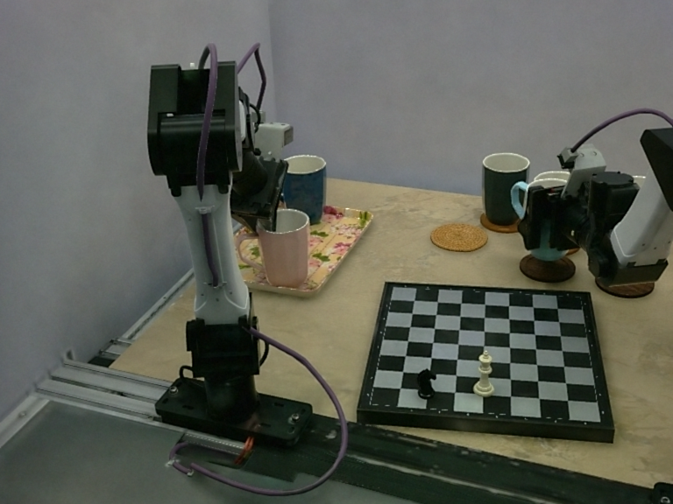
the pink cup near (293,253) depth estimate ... 4.3 ft
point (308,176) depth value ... 4.9 ft
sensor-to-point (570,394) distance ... 3.5 ft
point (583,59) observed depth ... 4.9 ft
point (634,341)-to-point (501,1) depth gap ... 0.9 ft
